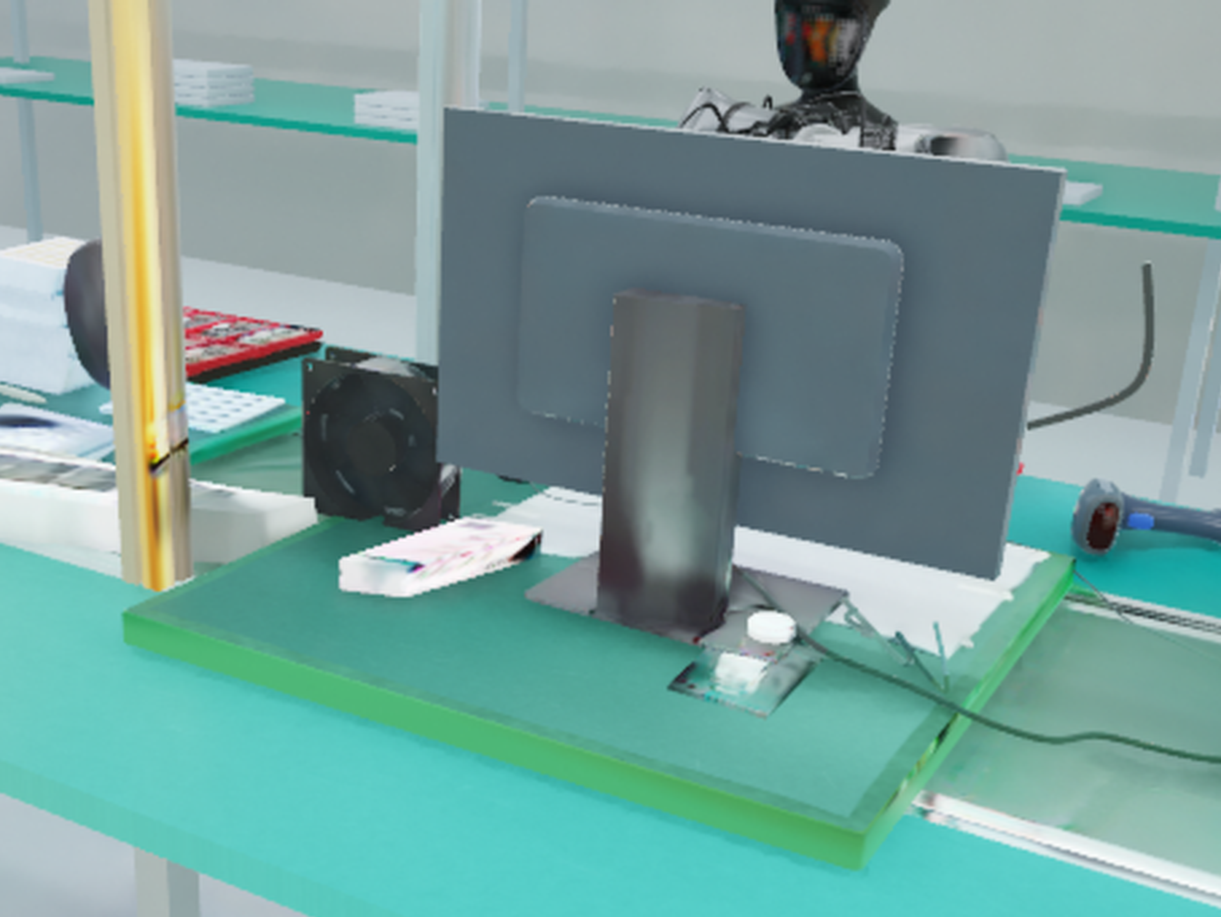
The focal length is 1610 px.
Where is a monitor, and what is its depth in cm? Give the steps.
Position in the image: (722, 372)
Edges: (703, 647), (756, 137)
Span in the image = √((756 − 703)² + (647 − 137)²) = 513 px
Physical span ≈ 37.5 cm
Distance = focal length × physical span / span in the image = 1610 × 37.5 / 513 = 117.7 cm
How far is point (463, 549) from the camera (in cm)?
130.9
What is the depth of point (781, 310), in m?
1.138
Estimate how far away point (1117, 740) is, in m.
1.130
